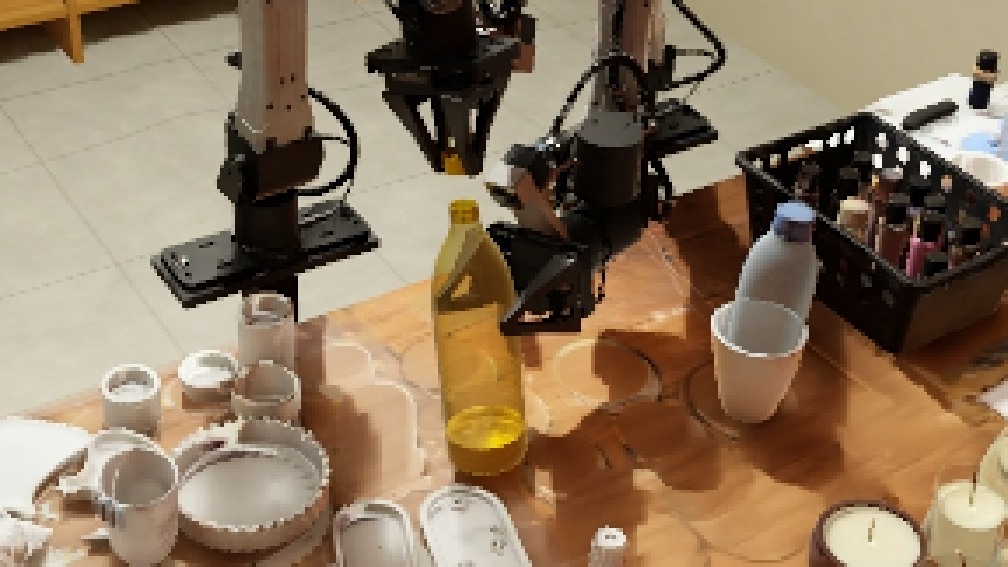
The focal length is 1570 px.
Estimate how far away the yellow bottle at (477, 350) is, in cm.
132.1
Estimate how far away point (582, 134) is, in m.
1.323
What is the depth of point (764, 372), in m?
1.336
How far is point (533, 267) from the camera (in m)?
1.308
